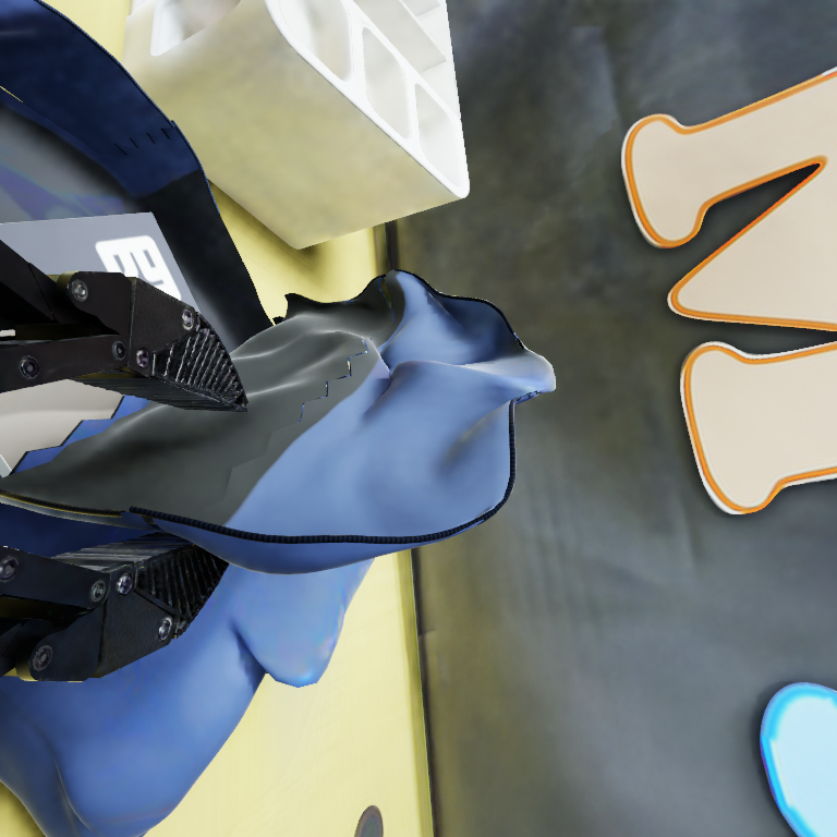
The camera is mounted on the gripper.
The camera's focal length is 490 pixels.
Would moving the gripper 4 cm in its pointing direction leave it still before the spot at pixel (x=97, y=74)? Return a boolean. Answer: true
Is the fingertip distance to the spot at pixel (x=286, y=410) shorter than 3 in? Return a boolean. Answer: true
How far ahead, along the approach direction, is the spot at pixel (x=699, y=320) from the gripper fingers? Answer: approx. 26.4 cm
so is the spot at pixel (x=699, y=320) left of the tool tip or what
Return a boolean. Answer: false
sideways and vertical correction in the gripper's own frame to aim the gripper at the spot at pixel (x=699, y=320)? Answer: right 31.6 cm / up 13.6 cm
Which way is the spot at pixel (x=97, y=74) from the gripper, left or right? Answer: left
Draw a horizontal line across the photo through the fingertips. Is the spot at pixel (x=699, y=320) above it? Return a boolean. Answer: true
